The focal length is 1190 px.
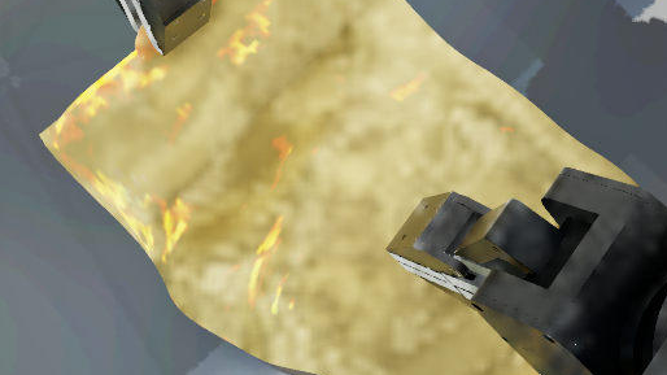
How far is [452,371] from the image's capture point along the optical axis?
485mm

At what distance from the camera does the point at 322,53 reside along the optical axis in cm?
55.5

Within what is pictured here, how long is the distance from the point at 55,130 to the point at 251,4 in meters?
0.10

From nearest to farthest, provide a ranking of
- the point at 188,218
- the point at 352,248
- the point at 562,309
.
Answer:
1. the point at 562,309
2. the point at 352,248
3. the point at 188,218

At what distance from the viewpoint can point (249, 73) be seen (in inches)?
21.61

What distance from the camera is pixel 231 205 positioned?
1.760ft

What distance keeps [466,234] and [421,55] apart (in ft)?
0.44

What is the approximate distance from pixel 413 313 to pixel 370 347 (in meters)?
0.02

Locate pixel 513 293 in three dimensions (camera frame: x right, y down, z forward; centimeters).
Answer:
(5.5, 3.3, 36.3)

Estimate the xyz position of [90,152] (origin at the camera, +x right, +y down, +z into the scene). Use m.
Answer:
(-0.108, -0.016, 0.536)

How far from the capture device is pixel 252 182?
21.18 inches

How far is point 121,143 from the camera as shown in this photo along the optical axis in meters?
0.54

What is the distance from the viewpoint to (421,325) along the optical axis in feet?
1.62

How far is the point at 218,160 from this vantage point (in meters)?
0.55

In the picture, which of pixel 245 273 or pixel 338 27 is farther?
pixel 338 27

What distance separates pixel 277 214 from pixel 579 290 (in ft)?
0.63

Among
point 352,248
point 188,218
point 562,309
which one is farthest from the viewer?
point 188,218

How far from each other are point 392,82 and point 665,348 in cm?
23.4

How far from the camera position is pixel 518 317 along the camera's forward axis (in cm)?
35.5

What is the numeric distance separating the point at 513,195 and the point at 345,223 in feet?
0.24

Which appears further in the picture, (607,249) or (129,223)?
(129,223)

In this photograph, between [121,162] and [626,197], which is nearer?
[626,197]

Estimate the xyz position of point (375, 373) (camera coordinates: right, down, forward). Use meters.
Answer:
(0.017, 0.076, 0.489)
